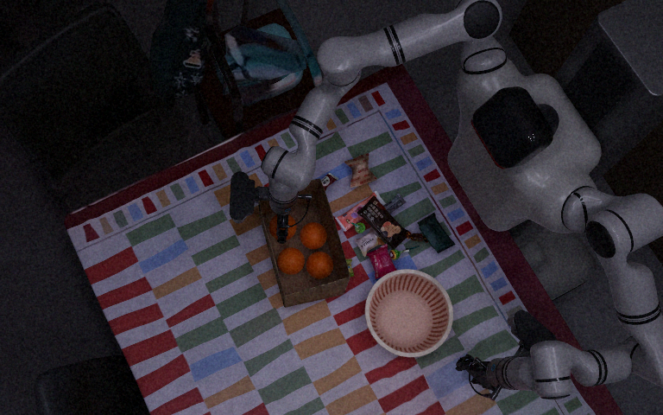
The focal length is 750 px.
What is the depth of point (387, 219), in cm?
174.9
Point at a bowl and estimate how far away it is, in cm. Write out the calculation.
Position in the image: (410, 310)
Opposite edges: (365, 312), (453, 312)
Span in pixels = 453 − 365 = 88 px
True span ≈ 19.2 cm
Distance from the camera = focal length × true span ÷ span in pixels = 750 × 19.2 ÷ 88 = 163.6 cm
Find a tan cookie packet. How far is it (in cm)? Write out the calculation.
Position in the image: (361, 163)
Opposite edges: (355, 158), (364, 184)
Span in pixels = √((364 − 355)² + (184 − 158)²) = 28 px
True span ≈ 6.5 cm
Distance from the camera = focal length × true span ÷ span in pixels = 750 × 6.5 ÷ 28 = 174.1 cm
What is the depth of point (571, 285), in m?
2.21
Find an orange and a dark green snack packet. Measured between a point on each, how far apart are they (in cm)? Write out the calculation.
Orange: pixel (286, 264), depth ≈ 165.9 cm
Dark green snack packet: pixel (432, 236), depth ≈ 175.6 cm
Gap in the image plane ≈ 34.1 cm
Depth gap = 175.6 − 165.9 = 9.7 cm
Distance = √(gap in the image plane² + depth gap²) = √(34.1² + 9.7²) = 35.5 cm
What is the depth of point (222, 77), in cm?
210.0
